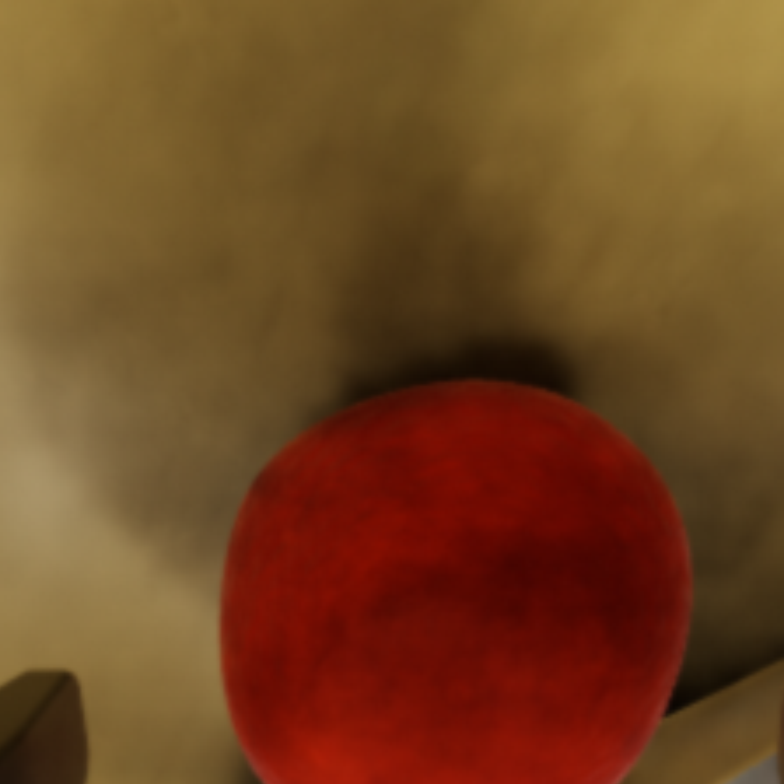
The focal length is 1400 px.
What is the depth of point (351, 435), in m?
0.125
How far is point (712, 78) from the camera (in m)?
0.119
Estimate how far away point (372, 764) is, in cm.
11.5
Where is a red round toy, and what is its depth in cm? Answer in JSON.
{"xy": [530, 540], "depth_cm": 11.2}
